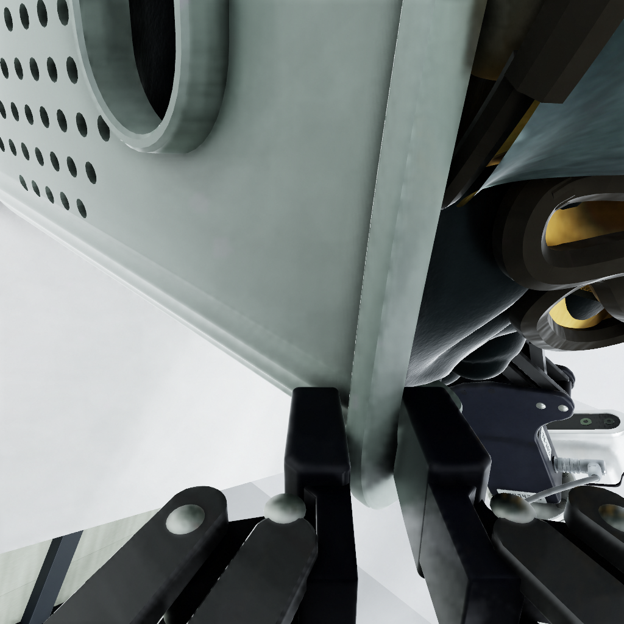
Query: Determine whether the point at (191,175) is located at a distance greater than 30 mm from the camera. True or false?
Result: true
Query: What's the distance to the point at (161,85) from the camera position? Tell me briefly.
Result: 76 mm.
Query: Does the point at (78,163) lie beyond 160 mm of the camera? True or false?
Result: false
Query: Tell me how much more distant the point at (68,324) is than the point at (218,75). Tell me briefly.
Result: 160 mm, approximately.
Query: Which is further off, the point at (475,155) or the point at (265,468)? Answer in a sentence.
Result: The point at (265,468) is further away.
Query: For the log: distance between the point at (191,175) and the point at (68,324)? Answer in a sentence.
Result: The distance is about 185 mm.
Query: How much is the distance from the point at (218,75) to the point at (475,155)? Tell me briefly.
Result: Estimated: 37 mm.
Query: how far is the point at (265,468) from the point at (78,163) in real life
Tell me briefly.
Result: ~408 mm
